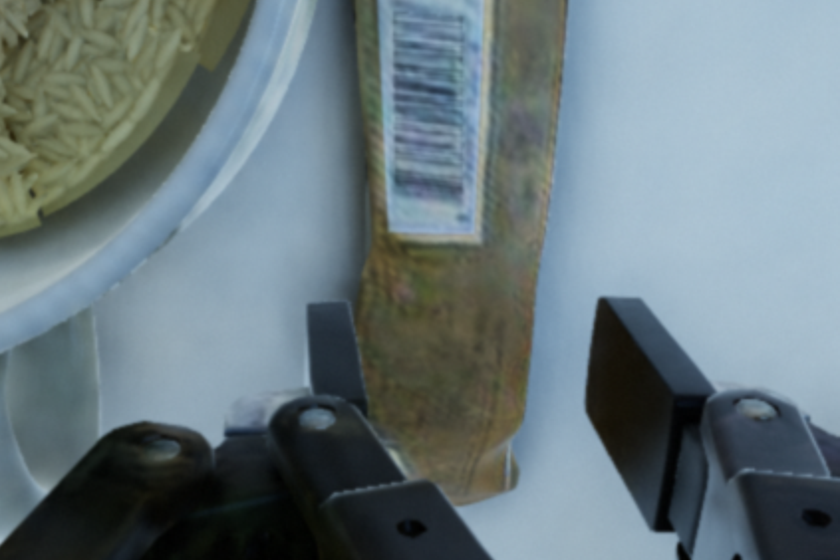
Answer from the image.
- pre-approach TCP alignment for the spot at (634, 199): 1.5 inches right and 0.6 inches up
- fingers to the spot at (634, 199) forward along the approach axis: 1.3 inches
